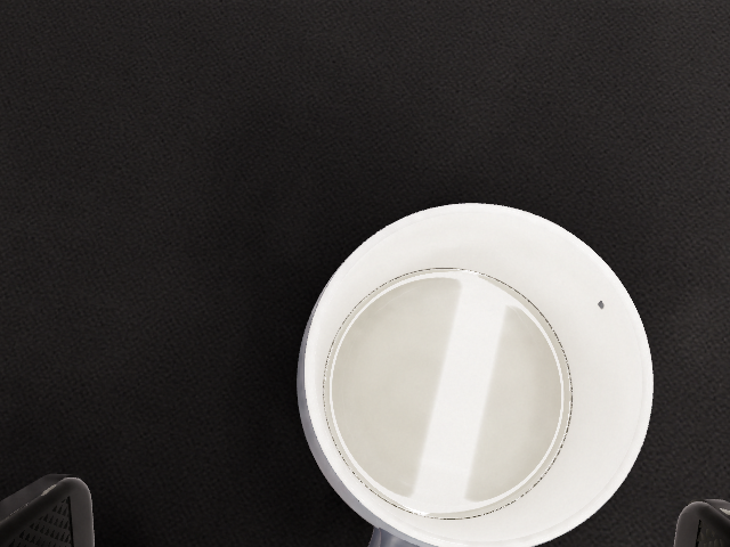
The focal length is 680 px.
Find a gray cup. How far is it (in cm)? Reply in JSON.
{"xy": [529, 376], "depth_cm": 22.6}
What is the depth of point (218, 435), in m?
0.237
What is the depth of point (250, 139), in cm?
26.2
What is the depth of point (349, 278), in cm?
19.5
